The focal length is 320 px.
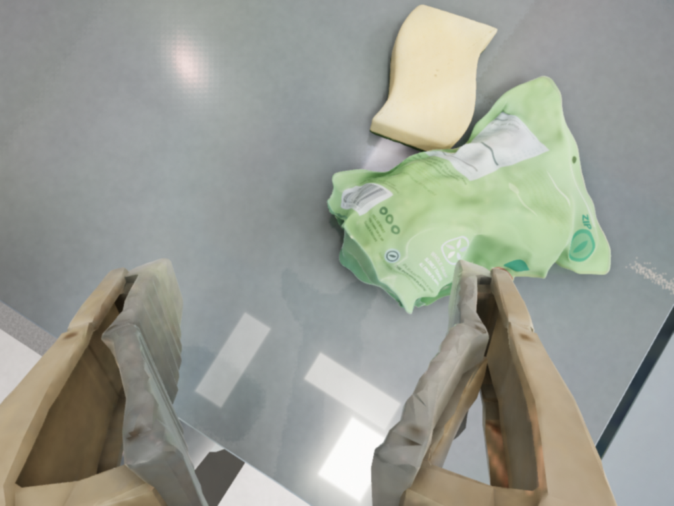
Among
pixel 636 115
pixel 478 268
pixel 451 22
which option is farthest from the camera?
pixel 636 115

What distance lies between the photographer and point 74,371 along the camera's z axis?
3.13 inches

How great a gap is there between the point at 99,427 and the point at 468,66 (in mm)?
311

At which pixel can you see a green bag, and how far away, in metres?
(466,209), 0.215 metres

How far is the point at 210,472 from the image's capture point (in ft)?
2.739

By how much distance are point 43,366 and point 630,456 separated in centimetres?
40.2

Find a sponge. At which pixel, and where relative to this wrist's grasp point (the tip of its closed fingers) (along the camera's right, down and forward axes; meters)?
[436,109], offset (0.086, -0.125, 0.128)

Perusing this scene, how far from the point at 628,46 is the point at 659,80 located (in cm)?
4.1

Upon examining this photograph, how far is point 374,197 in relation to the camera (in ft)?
0.759

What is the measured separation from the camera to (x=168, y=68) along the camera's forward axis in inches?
11.28

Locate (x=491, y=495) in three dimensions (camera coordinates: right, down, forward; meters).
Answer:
(0.025, 0.039, 0.052)

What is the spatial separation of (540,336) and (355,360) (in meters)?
0.157

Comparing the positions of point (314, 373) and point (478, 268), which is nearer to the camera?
point (478, 268)

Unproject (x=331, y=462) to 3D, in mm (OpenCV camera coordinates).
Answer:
(-5, 172, 267)

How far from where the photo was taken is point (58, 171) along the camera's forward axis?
0.921 feet

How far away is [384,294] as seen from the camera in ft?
0.903

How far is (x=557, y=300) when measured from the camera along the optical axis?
275 millimetres

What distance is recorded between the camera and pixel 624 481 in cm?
27.4

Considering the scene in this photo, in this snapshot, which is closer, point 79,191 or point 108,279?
point 108,279
